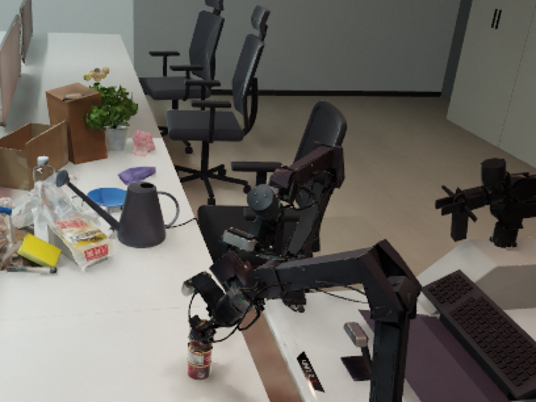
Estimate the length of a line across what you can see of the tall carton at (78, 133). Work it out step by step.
Actual size ~ 32.0 cm
Opposite edges: (71, 84), (83, 162)
Size in the image = sqrt((83 - 71)**2 + (162 - 84)**2) = 79 px
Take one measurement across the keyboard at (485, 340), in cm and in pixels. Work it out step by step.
Actual size ~ 13.0 cm
Opposite edges: (470, 355), (510, 316)
Size in the image = sqrt((510 - 470)**2 + (355 - 316)**2) = 56 px
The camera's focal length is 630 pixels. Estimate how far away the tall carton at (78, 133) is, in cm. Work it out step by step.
Distance = focal length * actual size / size in the image = 630 * 32.0 / 79 = 255.2 cm
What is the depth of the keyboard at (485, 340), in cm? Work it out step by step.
Distance = focal length * actual size / size in the image = 630 * 13.0 / 56 = 146.2 cm
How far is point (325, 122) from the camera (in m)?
2.773
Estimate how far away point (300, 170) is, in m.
1.467
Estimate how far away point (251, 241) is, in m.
1.325
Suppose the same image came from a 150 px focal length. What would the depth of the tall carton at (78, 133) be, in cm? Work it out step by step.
Distance = focal length * actual size / size in the image = 150 * 32.0 / 79 = 60.8 cm
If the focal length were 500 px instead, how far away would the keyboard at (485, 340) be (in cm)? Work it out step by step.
Distance = focal length * actual size / size in the image = 500 * 13.0 / 56 = 116.1 cm
